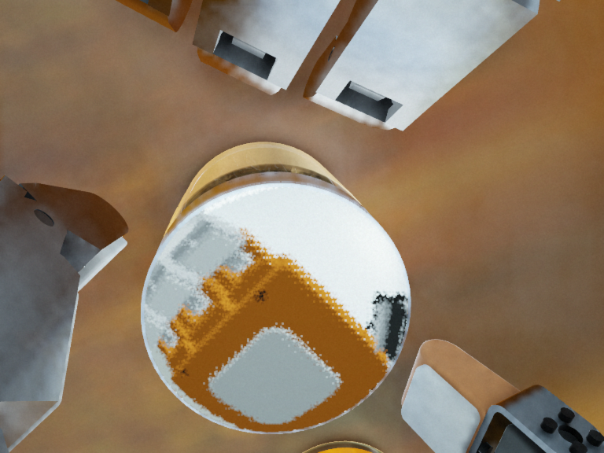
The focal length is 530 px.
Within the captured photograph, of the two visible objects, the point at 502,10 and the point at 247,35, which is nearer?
the point at 502,10

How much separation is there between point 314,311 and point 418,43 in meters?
0.08

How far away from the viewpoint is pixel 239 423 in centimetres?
16.6

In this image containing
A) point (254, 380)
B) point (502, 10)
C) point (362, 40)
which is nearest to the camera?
point (502, 10)

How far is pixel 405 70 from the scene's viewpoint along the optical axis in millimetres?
146

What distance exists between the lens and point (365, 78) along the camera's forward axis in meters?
0.15

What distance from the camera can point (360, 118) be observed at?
18.4 cm

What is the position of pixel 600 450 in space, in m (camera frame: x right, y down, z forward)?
(0.077, 0.058, 0.137)

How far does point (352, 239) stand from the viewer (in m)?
0.15

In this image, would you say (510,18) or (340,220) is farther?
(340,220)

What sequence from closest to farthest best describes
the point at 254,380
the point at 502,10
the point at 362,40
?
1. the point at 502,10
2. the point at 362,40
3. the point at 254,380

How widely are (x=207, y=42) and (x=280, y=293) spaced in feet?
0.25

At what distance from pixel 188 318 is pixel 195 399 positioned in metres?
0.03

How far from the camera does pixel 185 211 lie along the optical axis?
16.2 centimetres

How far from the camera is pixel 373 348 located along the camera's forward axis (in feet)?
0.54

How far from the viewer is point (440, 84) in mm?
147

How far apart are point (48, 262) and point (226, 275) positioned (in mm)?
58

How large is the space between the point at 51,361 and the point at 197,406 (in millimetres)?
89

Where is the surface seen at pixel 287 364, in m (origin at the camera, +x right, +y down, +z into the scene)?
(-0.004, 0.042, 0.162)

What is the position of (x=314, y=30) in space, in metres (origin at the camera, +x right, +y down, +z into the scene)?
(0.003, -0.051, 0.139)

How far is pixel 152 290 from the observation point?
0.15 m

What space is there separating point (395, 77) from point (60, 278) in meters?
0.10

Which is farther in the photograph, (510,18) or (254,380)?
(254,380)
